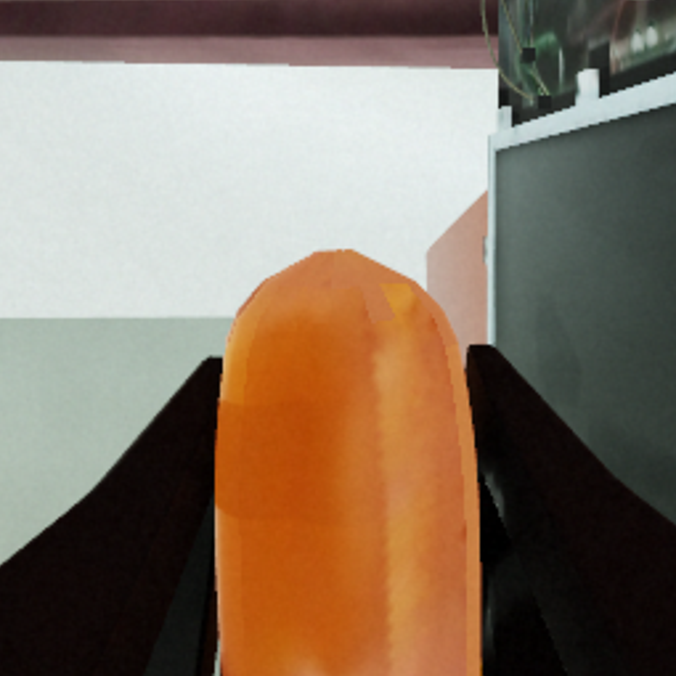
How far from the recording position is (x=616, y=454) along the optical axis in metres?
0.325

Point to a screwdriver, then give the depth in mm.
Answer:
(324, 451), 91 mm

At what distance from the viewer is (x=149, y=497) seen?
0.081 m

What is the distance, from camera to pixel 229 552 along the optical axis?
3.84 inches

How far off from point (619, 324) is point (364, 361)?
24.5cm

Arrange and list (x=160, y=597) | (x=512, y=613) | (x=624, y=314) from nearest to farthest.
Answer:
(x=160, y=597) < (x=512, y=613) < (x=624, y=314)

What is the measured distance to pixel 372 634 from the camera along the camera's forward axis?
93mm

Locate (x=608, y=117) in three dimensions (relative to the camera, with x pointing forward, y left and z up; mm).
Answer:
(317, -94, 76)

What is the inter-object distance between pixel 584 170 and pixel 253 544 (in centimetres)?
27.8

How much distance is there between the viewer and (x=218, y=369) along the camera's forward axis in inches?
4.23

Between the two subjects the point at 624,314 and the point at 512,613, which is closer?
the point at 512,613

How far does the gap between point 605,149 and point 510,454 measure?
0.259 meters

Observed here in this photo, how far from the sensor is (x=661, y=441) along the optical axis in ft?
0.957

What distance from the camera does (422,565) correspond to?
97mm

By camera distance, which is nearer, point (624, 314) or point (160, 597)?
point (160, 597)

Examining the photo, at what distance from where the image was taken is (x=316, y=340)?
0.302 ft

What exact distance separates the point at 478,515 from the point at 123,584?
4.5 centimetres

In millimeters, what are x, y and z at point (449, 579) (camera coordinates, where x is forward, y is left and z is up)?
(98, -11, -24)
